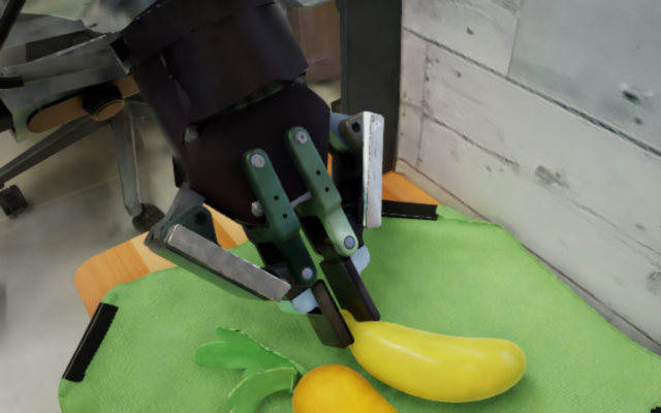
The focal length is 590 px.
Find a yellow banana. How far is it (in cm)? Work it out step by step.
Position in the image: (409, 354)
Edge pixels: (422, 397), (434, 333)
Size in pixels = √((434 - 422)² + (397 - 333)²) = 65 px
Actual size ≈ 3.0 cm
Distance from the camera = focal length × actual size / size in pixels = 590 × 3.0 / 65 = 27.2 cm
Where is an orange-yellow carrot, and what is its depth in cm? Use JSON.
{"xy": [281, 373], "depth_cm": 30.1}
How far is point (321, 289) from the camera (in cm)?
27.7
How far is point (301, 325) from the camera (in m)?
0.348
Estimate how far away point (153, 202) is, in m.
1.369
